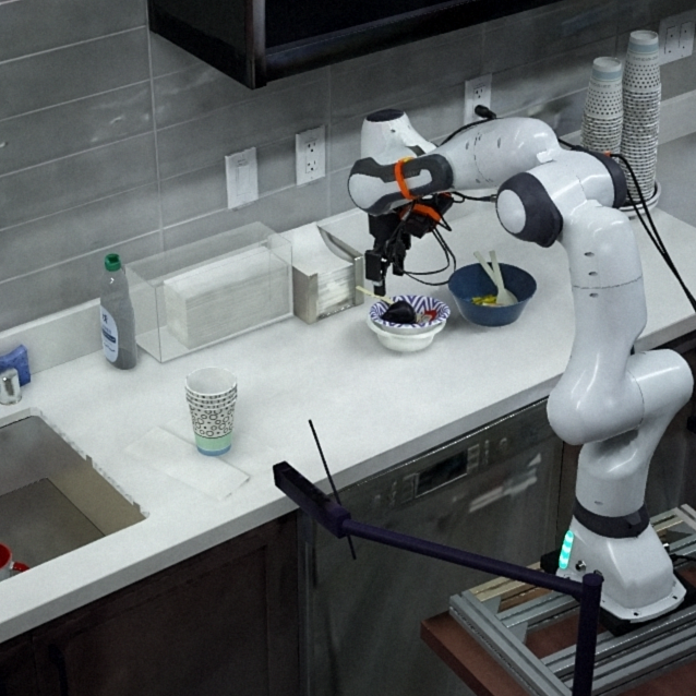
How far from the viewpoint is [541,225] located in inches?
100.93

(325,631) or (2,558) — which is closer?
(2,558)

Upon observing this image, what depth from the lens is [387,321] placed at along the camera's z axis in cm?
323.4

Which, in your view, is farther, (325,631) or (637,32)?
(637,32)

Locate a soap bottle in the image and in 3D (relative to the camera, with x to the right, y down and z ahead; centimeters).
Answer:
(112,302), at (-43.3, -8.3, 312.8)

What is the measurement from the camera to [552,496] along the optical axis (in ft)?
11.001

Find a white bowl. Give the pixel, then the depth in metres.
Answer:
(398,346), 3.247 metres

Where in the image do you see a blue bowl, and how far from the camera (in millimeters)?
[517,283], 3405 millimeters

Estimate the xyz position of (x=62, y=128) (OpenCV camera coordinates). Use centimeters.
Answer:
(-50.6, -39.0, 301.6)

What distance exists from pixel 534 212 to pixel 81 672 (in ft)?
3.477

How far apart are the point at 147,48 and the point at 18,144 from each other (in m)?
0.294

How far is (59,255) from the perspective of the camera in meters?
3.132

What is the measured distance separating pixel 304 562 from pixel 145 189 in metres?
0.762

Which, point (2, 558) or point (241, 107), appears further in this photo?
point (241, 107)

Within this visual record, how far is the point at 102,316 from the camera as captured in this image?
317.7cm

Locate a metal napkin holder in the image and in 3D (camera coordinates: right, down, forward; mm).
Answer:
[307, 288], at (-79, -116, 3302)

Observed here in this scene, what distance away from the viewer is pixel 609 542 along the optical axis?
2.726 meters

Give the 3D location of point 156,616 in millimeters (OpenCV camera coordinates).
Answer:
(-321, 451, 2853)

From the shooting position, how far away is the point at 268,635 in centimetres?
304.7

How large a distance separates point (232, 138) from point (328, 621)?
36.81 inches

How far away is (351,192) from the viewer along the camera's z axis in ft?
9.559
